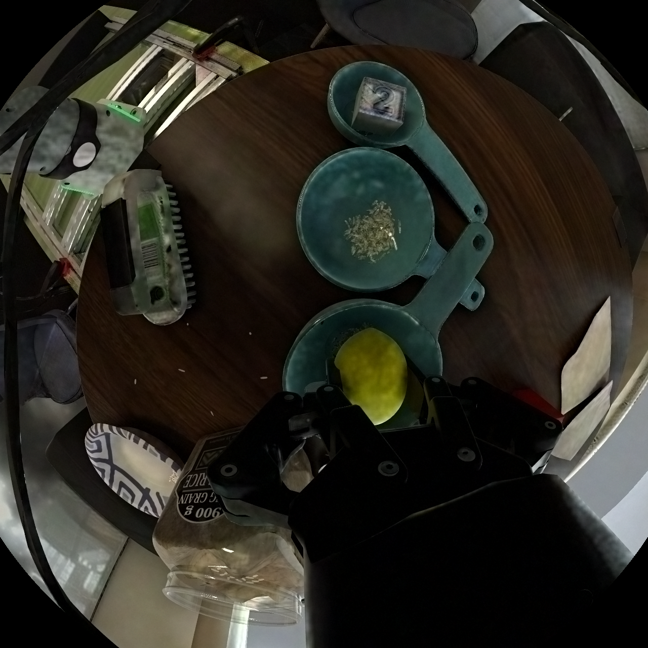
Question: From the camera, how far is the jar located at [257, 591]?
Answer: 87 mm

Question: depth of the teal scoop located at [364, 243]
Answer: 167 mm

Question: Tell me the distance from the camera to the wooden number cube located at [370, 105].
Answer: 115 mm

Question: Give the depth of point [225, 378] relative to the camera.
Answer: 202 mm

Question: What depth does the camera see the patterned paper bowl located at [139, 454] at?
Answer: 228 mm

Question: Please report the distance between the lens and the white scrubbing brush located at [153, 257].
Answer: 145 mm

